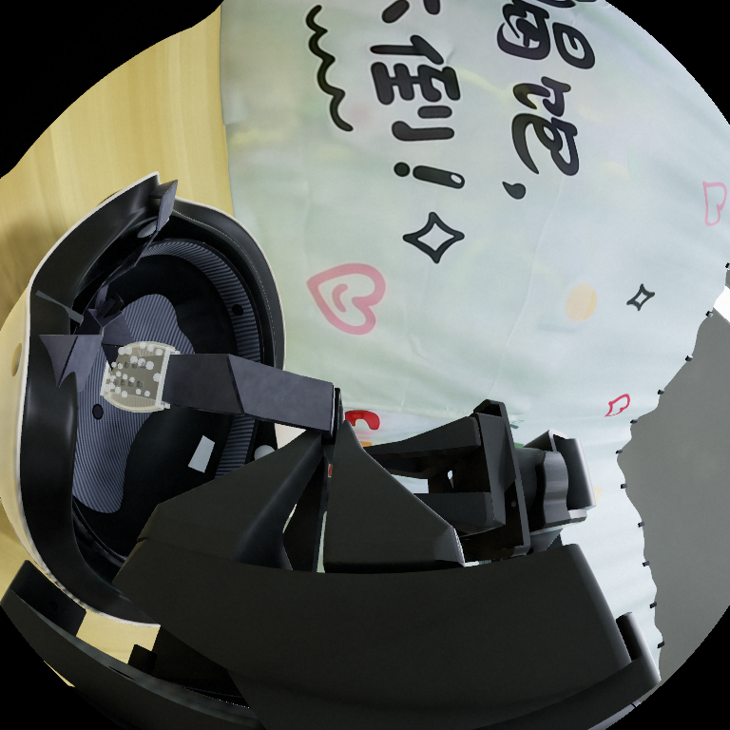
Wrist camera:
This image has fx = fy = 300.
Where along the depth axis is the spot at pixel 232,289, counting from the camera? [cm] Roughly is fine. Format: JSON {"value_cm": 21}
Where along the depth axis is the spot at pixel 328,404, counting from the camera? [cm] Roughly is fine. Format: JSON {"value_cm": 9}
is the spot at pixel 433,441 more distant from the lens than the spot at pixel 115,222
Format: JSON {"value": true}
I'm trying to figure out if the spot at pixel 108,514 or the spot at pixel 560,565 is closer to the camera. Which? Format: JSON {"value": "spot at pixel 560,565"}
